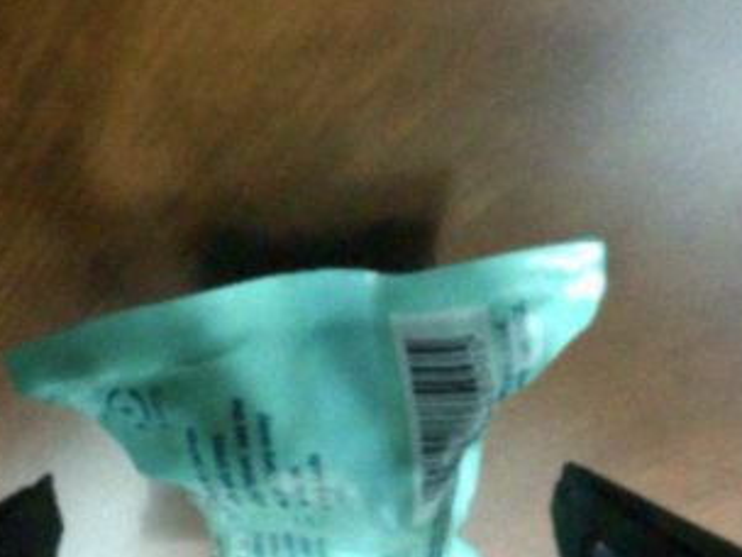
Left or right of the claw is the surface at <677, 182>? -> Right.
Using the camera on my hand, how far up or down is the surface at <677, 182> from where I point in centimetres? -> Up by 6 cm.
